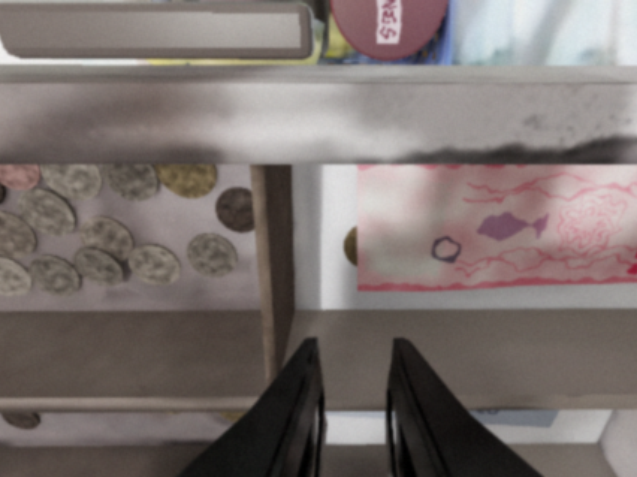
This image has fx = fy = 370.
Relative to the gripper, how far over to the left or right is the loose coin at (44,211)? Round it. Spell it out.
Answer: five inches to the left
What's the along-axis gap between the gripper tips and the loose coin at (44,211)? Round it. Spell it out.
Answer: three inches
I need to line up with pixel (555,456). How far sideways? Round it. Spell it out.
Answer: five inches to the right
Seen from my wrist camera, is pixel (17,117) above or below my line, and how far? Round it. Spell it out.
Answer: two inches up
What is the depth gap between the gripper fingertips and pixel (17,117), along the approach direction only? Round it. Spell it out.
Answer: one inch
